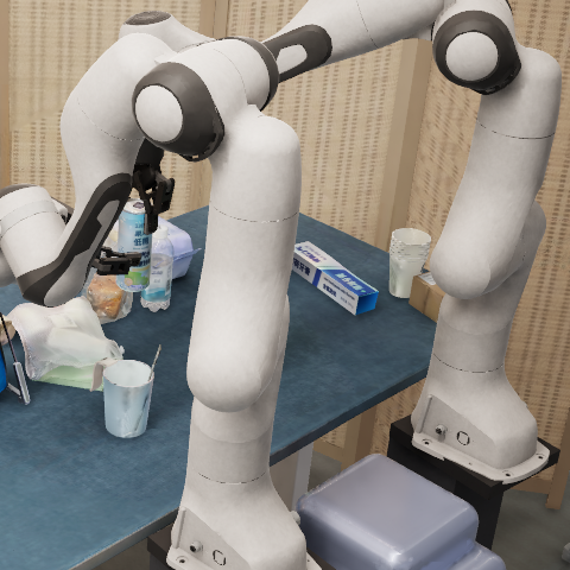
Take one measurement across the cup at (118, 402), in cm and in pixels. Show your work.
Physical size ≈ 12.1 cm
Endpoints: (114, 435), (125, 359)
Size in pixels = √((125 - 114)² + (435 - 359)²) = 77 px
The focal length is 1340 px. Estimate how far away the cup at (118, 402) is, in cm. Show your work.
Distance = focal length · physical size / size in pixels = 1340 · 12.1 / 77 = 210.6 cm
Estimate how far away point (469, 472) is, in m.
2.050
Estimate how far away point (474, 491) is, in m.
2.049
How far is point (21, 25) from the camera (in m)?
3.065
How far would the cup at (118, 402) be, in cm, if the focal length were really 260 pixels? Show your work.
Distance = focal length · physical size / size in pixels = 260 · 12.1 / 77 = 40.9 cm
